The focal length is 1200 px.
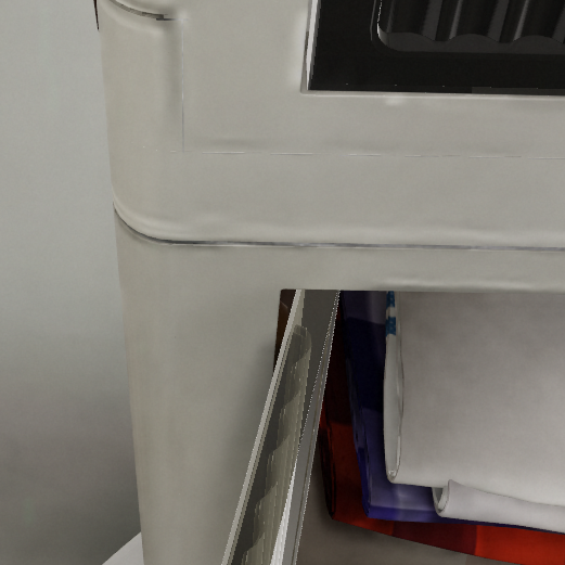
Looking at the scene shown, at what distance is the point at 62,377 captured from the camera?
0.928 metres

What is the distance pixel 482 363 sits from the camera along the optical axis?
473 millimetres

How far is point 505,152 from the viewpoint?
23.6 cm

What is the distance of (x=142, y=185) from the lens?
0.244 meters

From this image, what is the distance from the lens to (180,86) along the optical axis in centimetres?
21.9

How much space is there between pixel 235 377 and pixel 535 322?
21.9 cm

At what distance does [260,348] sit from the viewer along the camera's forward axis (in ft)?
0.954

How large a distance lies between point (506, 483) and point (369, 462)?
0.051 metres

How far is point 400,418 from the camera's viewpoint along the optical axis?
17.90 inches

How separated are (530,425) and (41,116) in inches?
14.44

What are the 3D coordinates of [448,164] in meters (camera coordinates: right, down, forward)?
(0.032, -0.023, 0.238)

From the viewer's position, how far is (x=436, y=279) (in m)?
0.269

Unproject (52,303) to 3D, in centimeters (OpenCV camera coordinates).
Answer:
(-16.4, 1.5, 84.8)

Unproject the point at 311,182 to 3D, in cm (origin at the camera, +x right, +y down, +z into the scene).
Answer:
(0.6, -2.0, 24.2)

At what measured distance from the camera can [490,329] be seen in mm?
484

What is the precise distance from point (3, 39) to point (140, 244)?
16.81 inches
